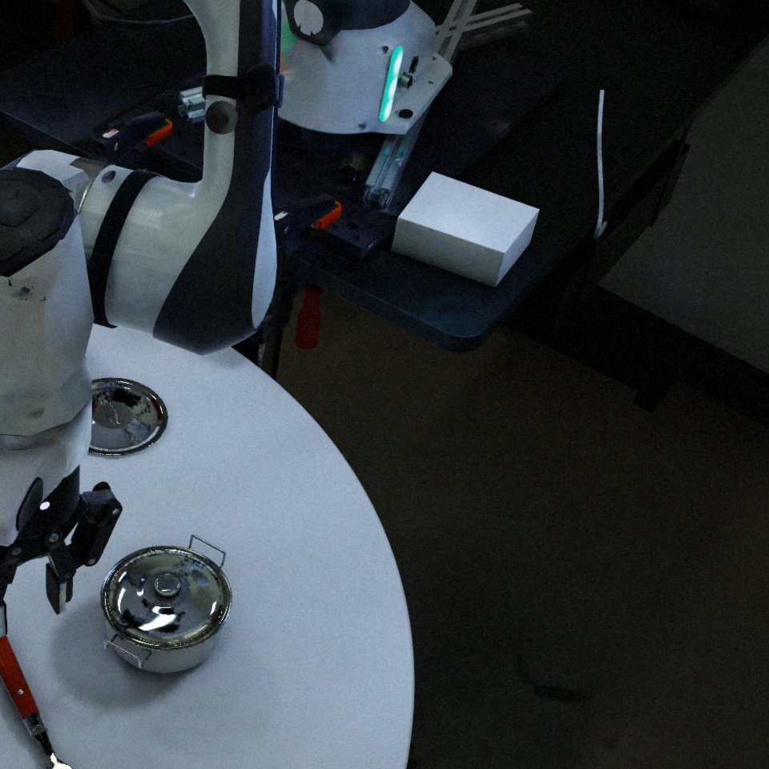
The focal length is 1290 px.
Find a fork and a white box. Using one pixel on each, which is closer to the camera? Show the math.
Fork: at (14, 677), depth ≈ 94.1 cm
White box: at (473, 221), depth ≈ 118.9 cm
Compare the depths: 94.1 < 118.9
Closer: fork
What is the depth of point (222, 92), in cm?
73.1
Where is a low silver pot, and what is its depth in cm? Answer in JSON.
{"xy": [152, 663], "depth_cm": 96.0}
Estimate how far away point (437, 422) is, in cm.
228.6
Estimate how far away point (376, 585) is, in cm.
105.9
